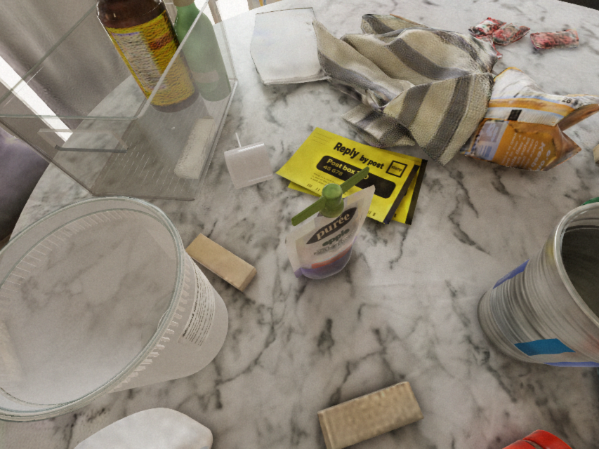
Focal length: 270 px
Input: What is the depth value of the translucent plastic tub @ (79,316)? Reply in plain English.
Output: The translucent plastic tub @ (79,316) sits about 0.201 meters away.
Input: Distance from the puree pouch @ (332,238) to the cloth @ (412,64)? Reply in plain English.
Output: Around 0.315 meters.
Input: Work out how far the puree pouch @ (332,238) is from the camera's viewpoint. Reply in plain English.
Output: 0.217 meters from the camera.
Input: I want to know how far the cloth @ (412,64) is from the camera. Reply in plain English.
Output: 0.380 meters.
